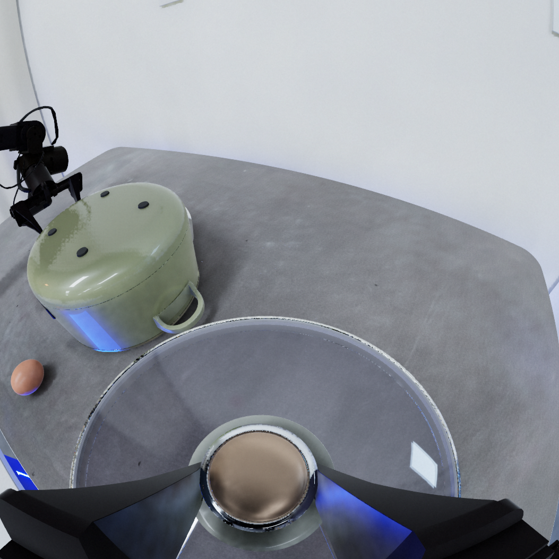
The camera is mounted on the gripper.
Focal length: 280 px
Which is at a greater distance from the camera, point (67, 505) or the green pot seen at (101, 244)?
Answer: The green pot seen at (101, 244).
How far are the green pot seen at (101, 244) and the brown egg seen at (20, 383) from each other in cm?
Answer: Approx. 22.7 cm.
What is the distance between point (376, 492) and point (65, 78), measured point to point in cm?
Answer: Approx. 145.4 cm.
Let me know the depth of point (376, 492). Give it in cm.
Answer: Approx. 6.1 cm.
